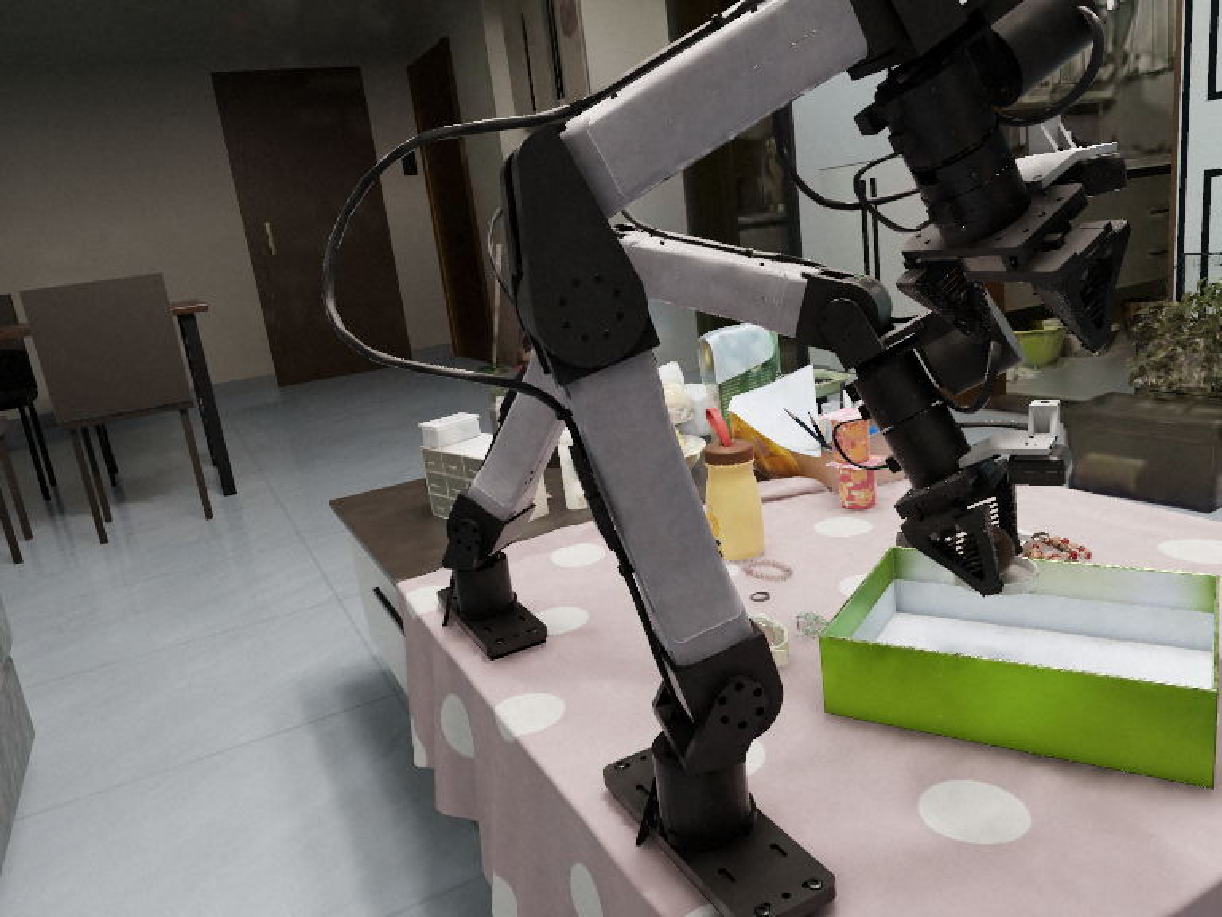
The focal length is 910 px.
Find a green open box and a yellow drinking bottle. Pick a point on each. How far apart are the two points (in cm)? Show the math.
Green open box: pixel (1103, 664), depth ≈ 77.7 cm
Yellow drinking bottle: pixel (731, 529), depth ≈ 110.6 cm
Difference across the image ≈ 29.1 cm
Depth difference = 110.6 − 77.7 = 32.9 cm
Straight-line distance = √(difference across the image² + depth difference²) = √(29.1² + 32.9²) = 43.9 cm
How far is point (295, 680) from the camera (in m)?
1.924
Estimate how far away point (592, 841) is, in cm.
66.1
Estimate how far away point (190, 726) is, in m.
1.784
